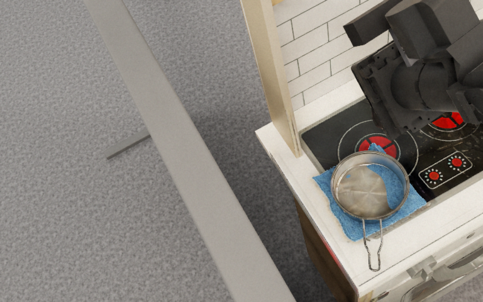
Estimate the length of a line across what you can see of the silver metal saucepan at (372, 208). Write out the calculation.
Real size ≈ 8.1 cm
Opposite edges: (351, 219), (409, 189)
Size in the image = √((409 - 351)² + (219 - 189)²) = 65 px
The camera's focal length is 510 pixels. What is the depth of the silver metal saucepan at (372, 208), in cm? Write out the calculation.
Distance = focal length × real size / size in the image = 510 × 8.1 / 65 = 63.6 cm
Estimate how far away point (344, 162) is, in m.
0.673
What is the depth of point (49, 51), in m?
1.898
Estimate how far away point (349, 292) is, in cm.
97.4
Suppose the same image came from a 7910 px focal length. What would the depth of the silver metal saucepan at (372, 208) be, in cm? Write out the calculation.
Distance = focal length × real size / size in the image = 7910 × 8.1 / 65 = 985.7 cm
